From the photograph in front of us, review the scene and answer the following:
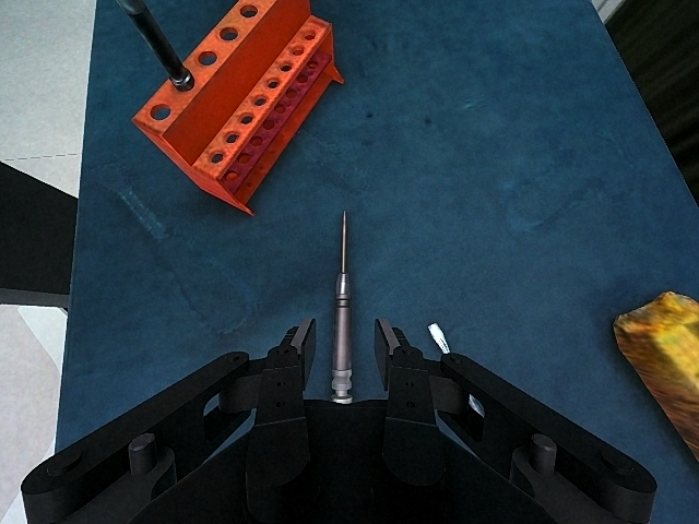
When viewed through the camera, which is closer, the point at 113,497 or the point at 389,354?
the point at 113,497

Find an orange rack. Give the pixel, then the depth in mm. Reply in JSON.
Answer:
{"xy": [249, 154], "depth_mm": 225}

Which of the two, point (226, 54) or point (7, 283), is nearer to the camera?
point (226, 54)

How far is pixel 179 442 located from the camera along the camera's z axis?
73 millimetres

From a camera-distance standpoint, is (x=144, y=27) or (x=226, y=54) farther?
(x=226, y=54)

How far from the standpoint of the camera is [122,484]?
0.059m

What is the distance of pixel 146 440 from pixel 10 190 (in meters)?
0.434

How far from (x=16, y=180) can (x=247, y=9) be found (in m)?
0.349

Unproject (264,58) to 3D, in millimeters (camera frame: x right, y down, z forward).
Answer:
(-69, -166, 207)

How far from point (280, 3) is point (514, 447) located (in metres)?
0.297

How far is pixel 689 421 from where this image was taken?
18.7 cm

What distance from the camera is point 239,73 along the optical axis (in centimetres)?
19.1

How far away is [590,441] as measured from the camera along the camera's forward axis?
0.063 m

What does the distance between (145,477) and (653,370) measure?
31.0cm

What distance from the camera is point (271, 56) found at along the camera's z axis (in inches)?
8.35

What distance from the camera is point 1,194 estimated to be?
286 mm

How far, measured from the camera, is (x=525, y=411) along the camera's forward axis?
73mm

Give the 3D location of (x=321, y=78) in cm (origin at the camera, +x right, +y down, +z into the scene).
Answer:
(-3.0, -19.9, 27.5)
